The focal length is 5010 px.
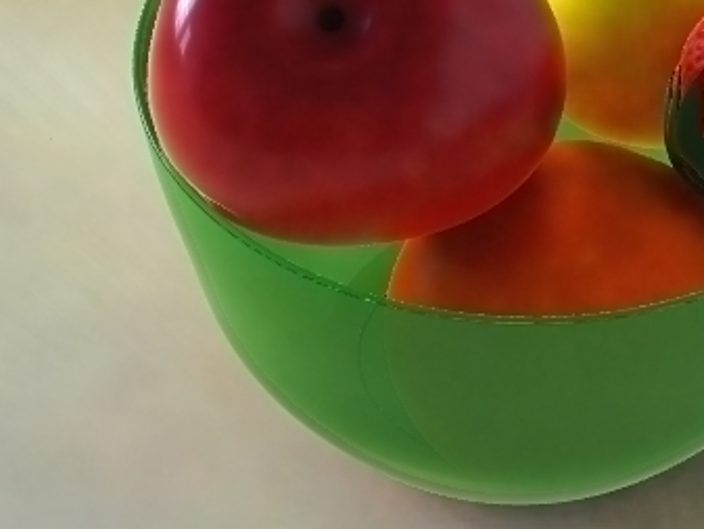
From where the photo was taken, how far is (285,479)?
101.9 centimetres

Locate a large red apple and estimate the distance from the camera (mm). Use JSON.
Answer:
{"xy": [372, 63], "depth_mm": 923}

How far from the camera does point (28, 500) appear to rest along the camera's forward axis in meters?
1.01

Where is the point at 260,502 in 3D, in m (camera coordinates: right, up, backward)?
(-0.019, -0.048, -1.014)

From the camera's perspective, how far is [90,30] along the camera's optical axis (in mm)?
1123

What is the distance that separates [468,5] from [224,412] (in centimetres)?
14.0

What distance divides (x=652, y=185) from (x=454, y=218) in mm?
48

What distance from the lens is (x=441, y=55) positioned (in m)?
0.92

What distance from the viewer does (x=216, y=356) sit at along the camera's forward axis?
1.05 metres

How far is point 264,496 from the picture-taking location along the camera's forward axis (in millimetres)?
1016

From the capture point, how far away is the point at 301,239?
3.132ft

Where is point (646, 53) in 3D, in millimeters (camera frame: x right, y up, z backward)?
(58, 42, -992)

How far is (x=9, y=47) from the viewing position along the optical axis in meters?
1.12
